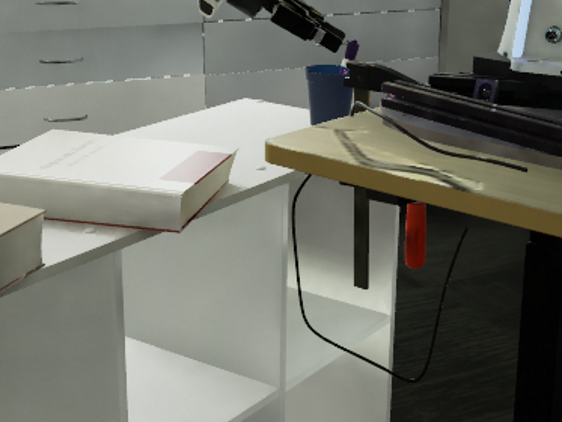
Operator: How far is the white book at pixel (136, 187) from me, looking through this camera? Report lengths in metres. Digits only.
Robot: 1.18
Operator: Of the spot at pixel (74, 256) and the spot at pixel (306, 12), which sits deeper in the scene?
Robot: spot at pixel (306, 12)
Operator: How far into the scene is the spot at pixel (526, 36), counting from the camera? Report lengths in metres. Digits only.
Robot: 1.14
